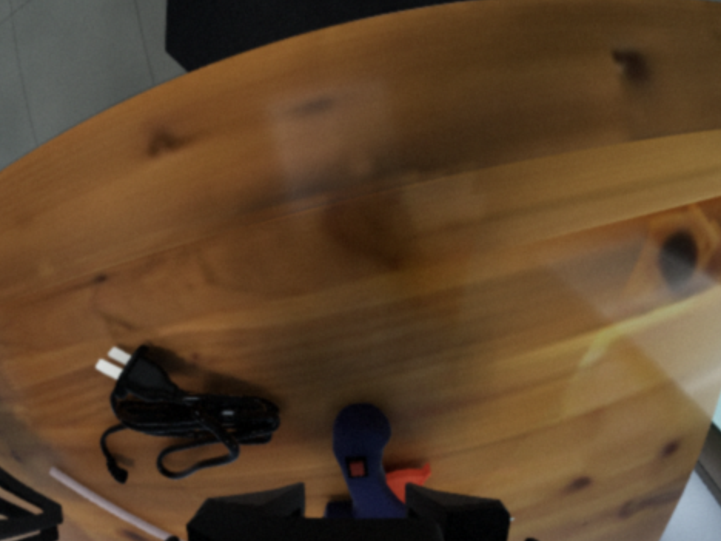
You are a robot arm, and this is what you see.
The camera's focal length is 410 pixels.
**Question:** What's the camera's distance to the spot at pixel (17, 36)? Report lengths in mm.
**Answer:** 697 mm

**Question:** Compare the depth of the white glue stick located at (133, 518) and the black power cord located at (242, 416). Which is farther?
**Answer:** The white glue stick

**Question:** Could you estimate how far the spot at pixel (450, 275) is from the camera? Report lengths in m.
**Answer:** 0.173 m

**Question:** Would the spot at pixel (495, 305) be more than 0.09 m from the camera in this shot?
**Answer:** Yes

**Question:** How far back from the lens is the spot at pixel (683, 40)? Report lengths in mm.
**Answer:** 131 mm

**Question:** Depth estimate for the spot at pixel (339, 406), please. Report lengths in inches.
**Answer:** 7.8 in

